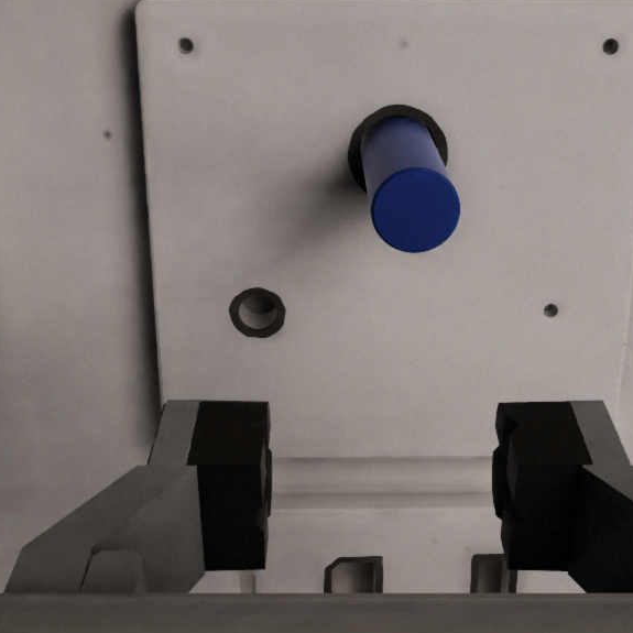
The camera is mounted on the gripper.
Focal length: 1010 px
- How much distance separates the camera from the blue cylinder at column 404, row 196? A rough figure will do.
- 0.18 meters
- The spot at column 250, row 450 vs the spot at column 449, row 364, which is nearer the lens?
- the spot at column 250, row 450
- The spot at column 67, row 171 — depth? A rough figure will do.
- 0.23 meters
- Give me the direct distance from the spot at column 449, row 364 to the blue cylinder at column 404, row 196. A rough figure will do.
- 0.07 meters
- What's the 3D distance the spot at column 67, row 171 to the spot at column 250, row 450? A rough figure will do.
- 0.12 meters
